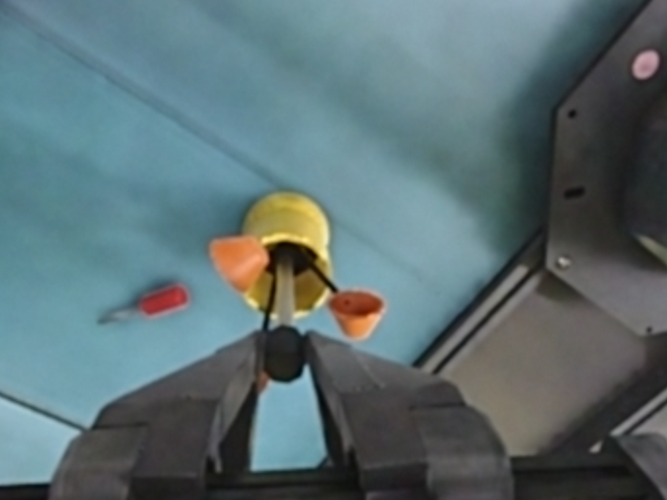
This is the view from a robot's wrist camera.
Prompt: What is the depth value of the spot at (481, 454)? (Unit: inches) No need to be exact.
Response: 3 inches

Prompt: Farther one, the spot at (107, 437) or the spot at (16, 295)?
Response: The spot at (16, 295)

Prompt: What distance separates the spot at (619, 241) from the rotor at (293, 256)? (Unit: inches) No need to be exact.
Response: 7 inches

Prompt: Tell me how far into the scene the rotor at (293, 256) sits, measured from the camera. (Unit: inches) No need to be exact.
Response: 9 inches

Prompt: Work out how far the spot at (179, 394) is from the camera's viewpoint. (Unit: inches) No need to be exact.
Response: 4 inches

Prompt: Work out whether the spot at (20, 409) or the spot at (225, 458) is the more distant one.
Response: The spot at (20, 409)

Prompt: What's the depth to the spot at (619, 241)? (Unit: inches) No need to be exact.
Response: 10 inches

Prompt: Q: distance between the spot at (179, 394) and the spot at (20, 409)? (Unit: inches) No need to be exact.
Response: 11 inches

